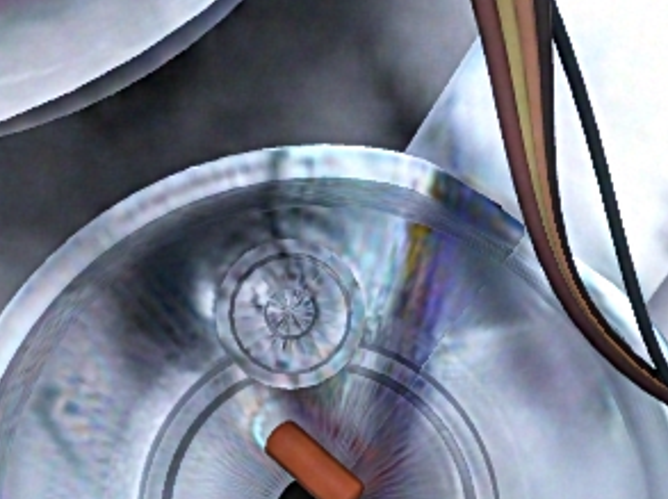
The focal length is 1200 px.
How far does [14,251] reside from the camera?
14.9cm

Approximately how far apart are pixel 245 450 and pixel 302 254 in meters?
0.024

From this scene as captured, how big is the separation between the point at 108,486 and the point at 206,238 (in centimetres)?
3.1

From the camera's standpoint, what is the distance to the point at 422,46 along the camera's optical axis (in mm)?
153

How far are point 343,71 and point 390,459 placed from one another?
4.9 centimetres

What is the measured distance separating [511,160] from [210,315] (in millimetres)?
60

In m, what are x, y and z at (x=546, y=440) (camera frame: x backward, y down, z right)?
(-0.140, 0.022, 0.024)

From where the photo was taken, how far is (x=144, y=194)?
124 millimetres

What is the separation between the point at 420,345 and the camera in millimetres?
142

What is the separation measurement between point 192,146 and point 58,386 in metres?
0.036

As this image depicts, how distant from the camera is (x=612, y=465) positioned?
13.6 cm

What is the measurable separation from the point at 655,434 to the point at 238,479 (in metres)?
0.046

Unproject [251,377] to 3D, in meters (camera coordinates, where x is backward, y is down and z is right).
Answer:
(-0.135, 0.014, -0.009)

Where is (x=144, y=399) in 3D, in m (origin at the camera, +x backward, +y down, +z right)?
(-0.140, 0.018, -0.022)

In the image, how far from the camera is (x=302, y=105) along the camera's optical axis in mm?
152

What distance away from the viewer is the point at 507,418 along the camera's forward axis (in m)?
0.142

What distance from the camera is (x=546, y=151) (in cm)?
8.9

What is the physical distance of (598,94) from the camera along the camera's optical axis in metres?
0.135
